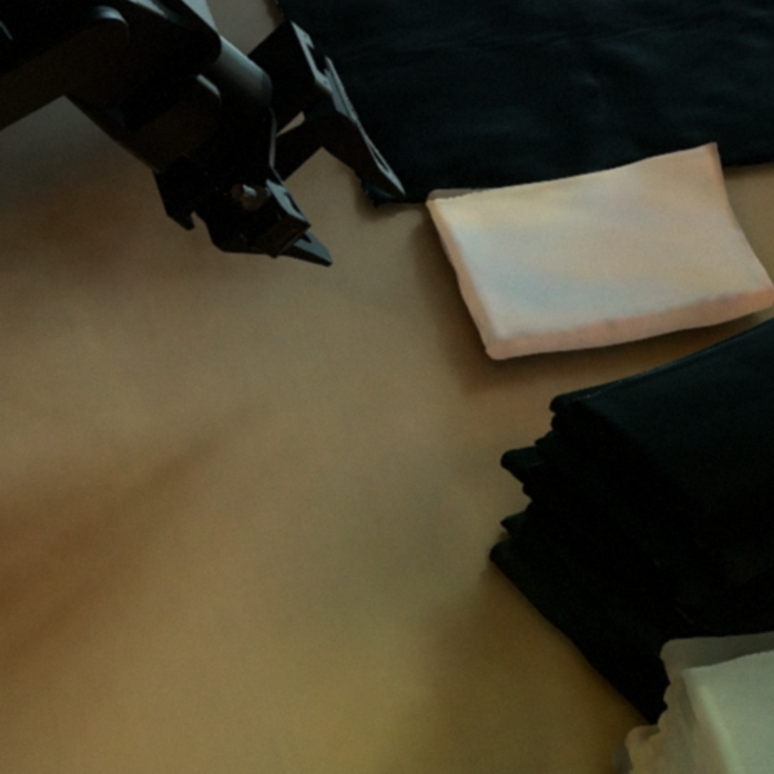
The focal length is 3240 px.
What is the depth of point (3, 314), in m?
1.70
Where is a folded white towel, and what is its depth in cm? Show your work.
Location: (673, 255)
Endpoints: (457, 278), (741, 230)
Size in pixels = sqrt((741 - 457)^2 + (278 - 230)^2) = 288 px
Physical size: about 16.0 cm
Distance from the camera = focal length * physical size / size in pixels = 3240 * 16.0 / 288 = 180.0 cm
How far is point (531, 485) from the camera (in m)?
1.54
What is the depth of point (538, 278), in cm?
171.4
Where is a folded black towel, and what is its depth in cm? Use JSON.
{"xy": [760, 415], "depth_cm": 146.9}
